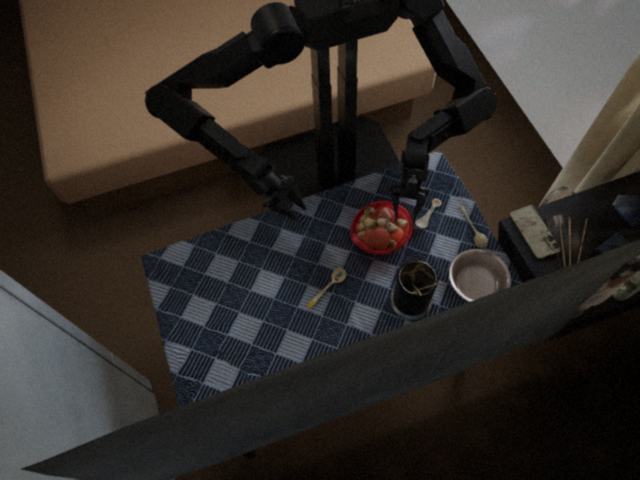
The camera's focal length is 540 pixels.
<question>Would the flat blue block @ 627,202 be more than 2.4m from the camera in this shot? Return a boolean.</question>
<answer>False</answer>
<question>The phone @ 542,238 — depth?</question>
<answer>1.59m.</answer>
<question>Which sits further from the lens, the large round fruit @ 372,235 or point 163,57?</question>
<answer>Point 163,57.</answer>
<question>I want to know how far point 570,437 is from the camera.</question>
<answer>2.11m.</answer>
